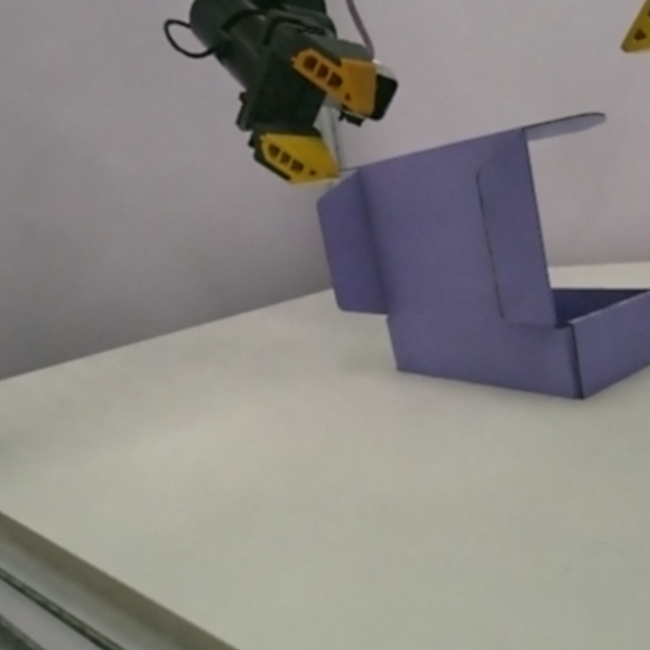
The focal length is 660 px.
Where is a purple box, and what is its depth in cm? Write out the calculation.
Pixel: (438, 228)
Endpoints: (466, 139), (526, 392)
Apparent size = √((526 − 466)² + (392 − 139)²) = 260 px
Physical size ≈ 14.4 cm
Distance from the camera = focal length × physical size / apparent size = 660 × 14.4 / 260 = 36.6 cm
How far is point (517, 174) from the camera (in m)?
0.32
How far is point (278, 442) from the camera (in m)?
0.35
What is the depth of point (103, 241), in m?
0.81
